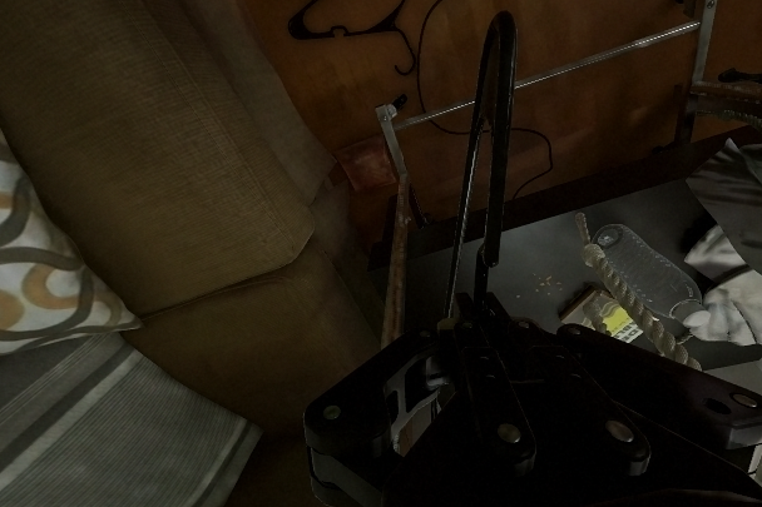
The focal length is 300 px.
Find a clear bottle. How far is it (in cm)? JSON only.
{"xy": [632, 263], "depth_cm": 42.0}
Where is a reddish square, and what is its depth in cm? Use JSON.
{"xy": [370, 153], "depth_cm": 84.1}
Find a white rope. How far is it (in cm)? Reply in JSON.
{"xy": [648, 328], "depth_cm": 21.4}
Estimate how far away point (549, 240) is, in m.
0.514
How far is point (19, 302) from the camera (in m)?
0.413
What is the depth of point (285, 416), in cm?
83.3
